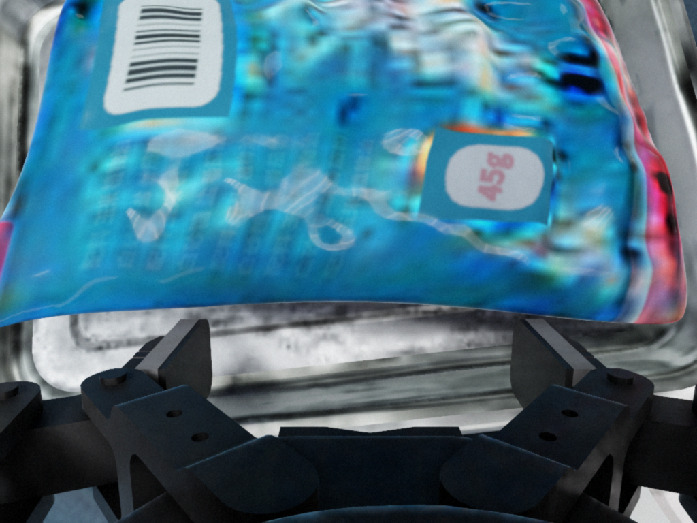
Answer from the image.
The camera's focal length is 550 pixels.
What is the Euclidean distance between the surface at (27, 37) and the surface at (365, 325)? Tell me briefly.
=> Best guess: 17 centimetres.
Work out how far the surface at (365, 325) is from the camera's viewpoint. Tell me briefly.
=> About 18 centimetres.
depth check: the surface at (3, 70) beyond the surface at (242, 274)?
=> yep
Depth of the surface at (469, 251) from the viewer? Tell me briefly.
=> Roughly 14 centimetres.
How far back from the lens is the surface at (27, 37)? Tell me briefly.
=> 20 centimetres from the camera.
